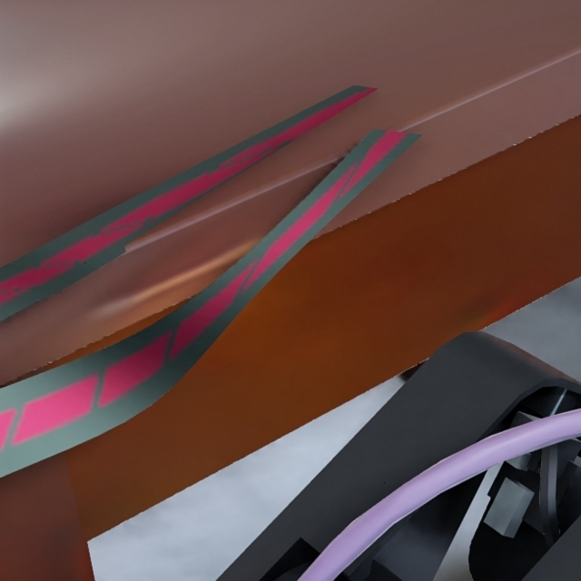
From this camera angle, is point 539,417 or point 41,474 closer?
point 539,417

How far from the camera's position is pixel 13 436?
559 millimetres

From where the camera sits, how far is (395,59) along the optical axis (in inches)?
28.85

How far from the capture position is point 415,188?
27.09 inches

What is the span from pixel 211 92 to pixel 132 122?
0.042 m

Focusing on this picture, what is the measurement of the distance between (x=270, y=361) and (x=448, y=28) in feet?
0.633

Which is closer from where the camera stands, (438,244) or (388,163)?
(388,163)

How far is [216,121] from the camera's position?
696 mm

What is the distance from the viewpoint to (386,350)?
2.378ft

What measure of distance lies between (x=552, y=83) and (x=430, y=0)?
4.06 inches

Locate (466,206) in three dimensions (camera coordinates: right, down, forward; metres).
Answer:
(0.080, -0.038, 0.723)

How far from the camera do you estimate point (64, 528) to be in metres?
0.645

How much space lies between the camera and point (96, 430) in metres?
0.565

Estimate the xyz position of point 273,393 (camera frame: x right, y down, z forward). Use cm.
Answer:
(-0.7, 4.5, 69.1)

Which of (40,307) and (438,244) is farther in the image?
(438,244)

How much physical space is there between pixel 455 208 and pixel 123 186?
0.159 meters

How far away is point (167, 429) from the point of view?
66.1cm
